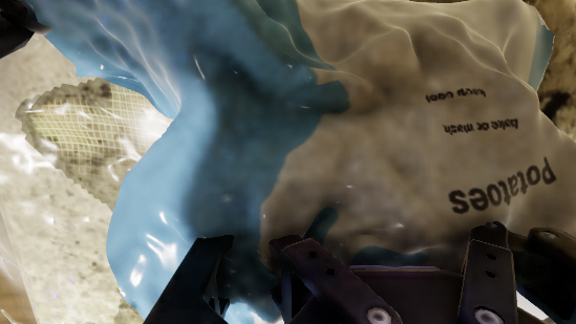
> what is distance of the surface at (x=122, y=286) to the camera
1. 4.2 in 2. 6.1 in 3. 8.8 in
1
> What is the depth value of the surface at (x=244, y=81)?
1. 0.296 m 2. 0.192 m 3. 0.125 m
3
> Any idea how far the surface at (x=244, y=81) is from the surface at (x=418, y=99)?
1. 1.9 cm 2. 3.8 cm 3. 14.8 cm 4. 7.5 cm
4
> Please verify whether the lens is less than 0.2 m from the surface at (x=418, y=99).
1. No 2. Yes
2
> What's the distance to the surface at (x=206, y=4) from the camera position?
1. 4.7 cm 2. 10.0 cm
2
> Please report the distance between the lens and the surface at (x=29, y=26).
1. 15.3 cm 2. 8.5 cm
2
